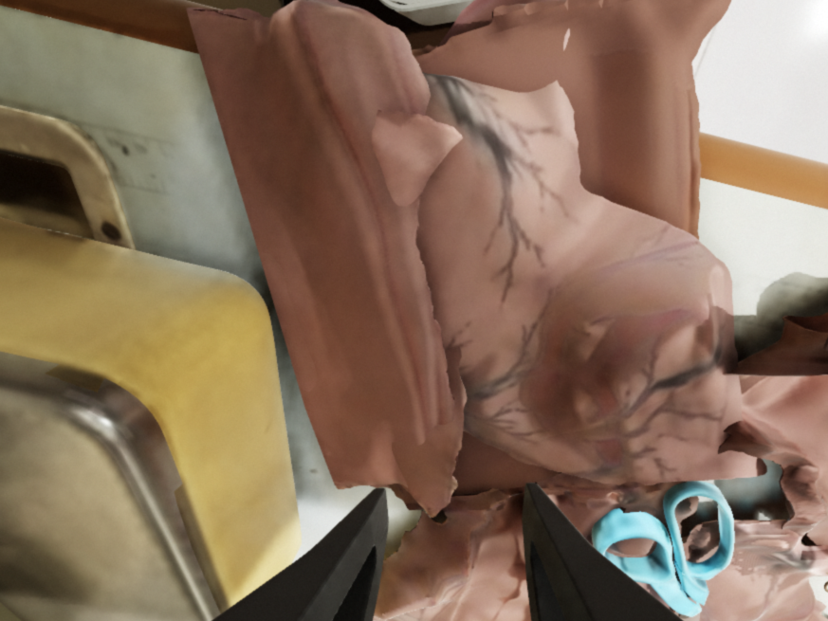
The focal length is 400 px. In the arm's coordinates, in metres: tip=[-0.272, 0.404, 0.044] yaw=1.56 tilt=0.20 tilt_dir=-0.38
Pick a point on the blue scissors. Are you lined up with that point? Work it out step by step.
Blue scissors: at (652, 571)
Going straight down, the gripper lands at: (474, 353)
Offset right in the picture ≈ 0.107 m
Offset up in the picture ≈ -0.132 m
Picture right, in the arm's axes = (cos(yaw), sin(yaw)) = (cos(1.56), sin(1.56)) = (0.011, 1.000)
Picture up, in the arm's axes = (-sin(yaw), cos(yaw)) = (-1.000, 0.011)
Move = offset right × picture right + offset up × picture up = 0.107 × (0.011, 1.000) + (-0.132) × (-1.000, 0.011) = (0.133, 0.106) m
New position = tip + move = (-0.272, 0.404) + (0.133, 0.106) = (-0.139, 0.510) m
Distance to move = √(0.133² + 0.106²) = 0.170 m
Lined up (within 0.02 m)? 0.170 ≥ 0.02, so no
